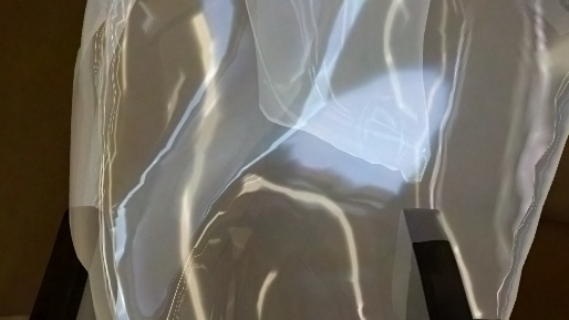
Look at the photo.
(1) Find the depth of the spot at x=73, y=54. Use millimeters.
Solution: 215 mm
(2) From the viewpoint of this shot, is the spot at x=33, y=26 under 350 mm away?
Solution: yes
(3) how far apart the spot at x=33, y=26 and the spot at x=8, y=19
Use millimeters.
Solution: 10 mm
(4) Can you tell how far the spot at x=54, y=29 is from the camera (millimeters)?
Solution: 205 mm
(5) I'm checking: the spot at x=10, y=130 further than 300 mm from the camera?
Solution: no
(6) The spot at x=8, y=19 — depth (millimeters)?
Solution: 186 mm
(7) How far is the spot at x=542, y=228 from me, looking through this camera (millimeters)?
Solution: 360 mm
